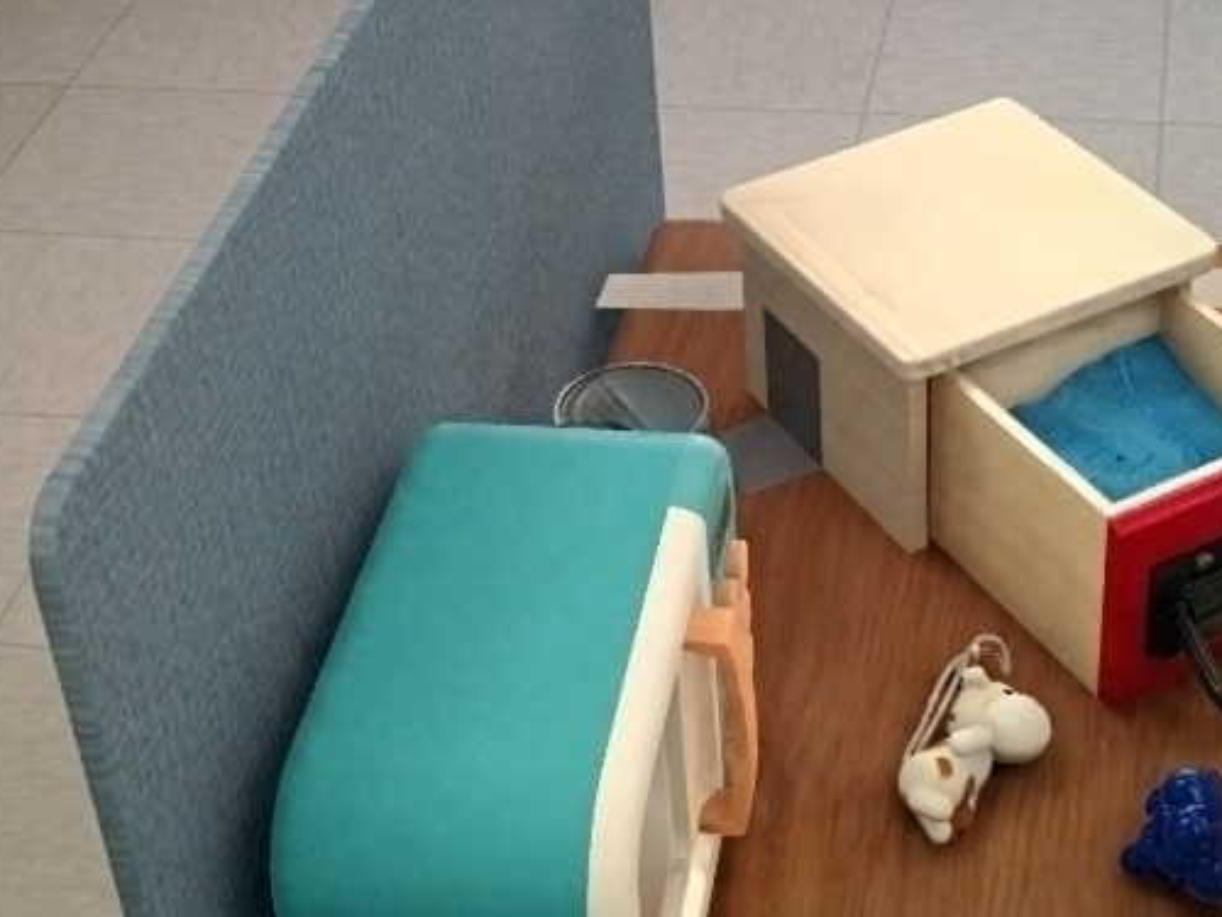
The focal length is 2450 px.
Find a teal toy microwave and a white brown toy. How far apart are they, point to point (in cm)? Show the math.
Teal toy microwave: at (580, 710), depth ~ 71.3 cm
White brown toy: at (1017, 725), depth ~ 86.7 cm
Offset in the image plane ~ 16.1 cm
Depth offset = 86.7 - 71.3 = 15.4 cm
Straight-line distance = sqrt(offset in the image plane**2 + depth offset**2) = sqrt(16.1**2 + 15.4**2) = 22.3 cm
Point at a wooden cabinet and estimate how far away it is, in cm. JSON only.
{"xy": [959, 209], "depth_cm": 100.8}
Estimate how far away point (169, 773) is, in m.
0.679
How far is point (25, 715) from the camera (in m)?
1.943
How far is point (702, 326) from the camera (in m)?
1.134
